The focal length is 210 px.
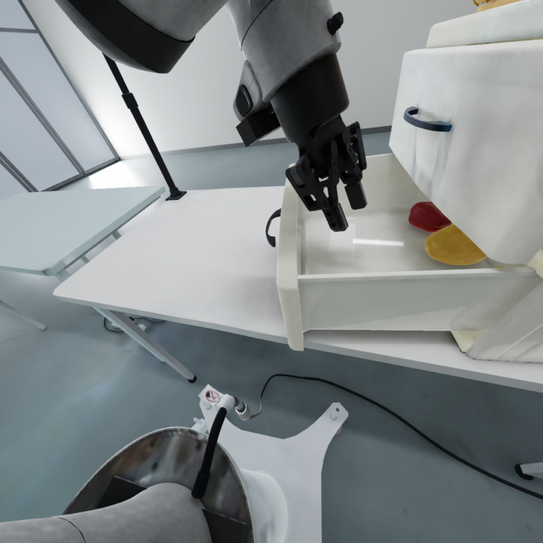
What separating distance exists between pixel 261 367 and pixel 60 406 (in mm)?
1069

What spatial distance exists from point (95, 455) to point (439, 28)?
1.654 m

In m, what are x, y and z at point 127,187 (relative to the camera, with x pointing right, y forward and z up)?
(-0.750, 1.087, 0.434)

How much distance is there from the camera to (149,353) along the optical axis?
1.230 m

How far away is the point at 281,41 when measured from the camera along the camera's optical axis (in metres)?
0.179

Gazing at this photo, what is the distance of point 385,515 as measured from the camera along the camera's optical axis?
0.672 metres

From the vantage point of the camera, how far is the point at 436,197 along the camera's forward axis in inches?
10.50

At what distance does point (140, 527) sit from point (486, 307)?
0.398m

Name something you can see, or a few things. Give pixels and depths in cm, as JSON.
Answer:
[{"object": "side table", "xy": [47, 233], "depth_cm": 82.6}]

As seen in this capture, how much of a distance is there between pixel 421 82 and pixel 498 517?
46.13 inches

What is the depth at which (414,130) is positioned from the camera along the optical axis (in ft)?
1.043

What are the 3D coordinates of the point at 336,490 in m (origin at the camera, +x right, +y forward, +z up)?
(0.228, 0.728, -0.761)

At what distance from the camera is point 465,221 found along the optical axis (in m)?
0.222

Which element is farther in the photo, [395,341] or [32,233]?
[32,233]

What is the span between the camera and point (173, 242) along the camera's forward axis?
2.078ft

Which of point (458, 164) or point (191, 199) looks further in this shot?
point (191, 199)

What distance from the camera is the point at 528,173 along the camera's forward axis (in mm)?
154

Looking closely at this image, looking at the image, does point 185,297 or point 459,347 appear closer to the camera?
point 459,347
